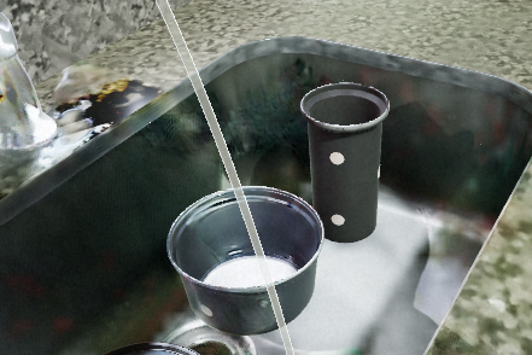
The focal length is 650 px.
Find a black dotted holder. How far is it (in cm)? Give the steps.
Location: (351, 150)
Edge pixels: (345, 83), (345, 242)
Apparent size = 242 − 83 = 159 px
Actual size ≈ 15.7 cm
Distance from the camera = focal length × actual size ÷ apparent size = 650 × 15.7 ÷ 159 = 64.2 cm
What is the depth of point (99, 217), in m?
0.55
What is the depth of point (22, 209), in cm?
47.4
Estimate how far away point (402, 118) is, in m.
0.66
